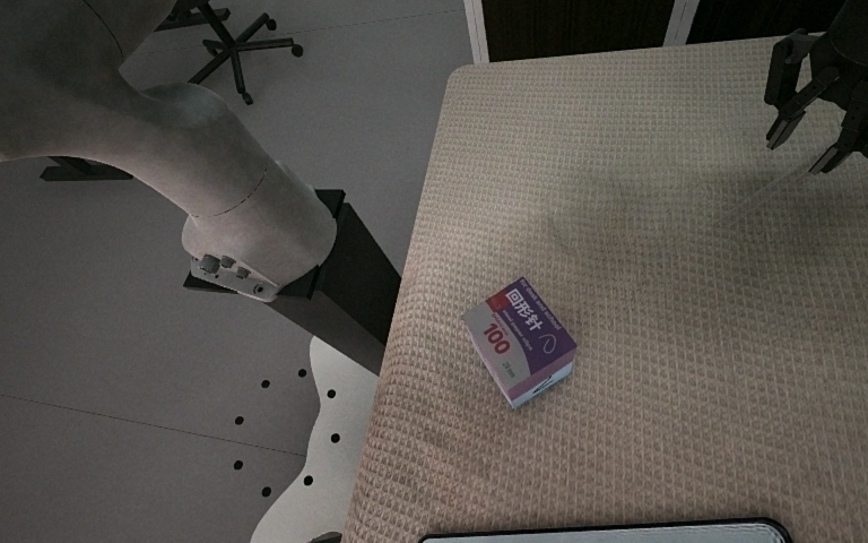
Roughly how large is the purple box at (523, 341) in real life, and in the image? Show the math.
Real size ≈ 8.1 cm
Edge pixels: (494, 295), (546, 378)
Size in pixels = √((546 − 494)² + (378 − 295)²) = 98 px
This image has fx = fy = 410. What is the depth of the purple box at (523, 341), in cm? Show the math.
Distance from the camera = focal length × real size / size in pixels = 410 × 8.1 / 98 = 33.9 cm
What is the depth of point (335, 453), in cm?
104.9
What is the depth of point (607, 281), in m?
0.447
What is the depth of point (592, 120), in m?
0.552
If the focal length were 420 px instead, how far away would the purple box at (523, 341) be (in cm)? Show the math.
Distance from the camera = focal length × real size / size in pixels = 420 × 8.1 / 98 = 34.7 cm
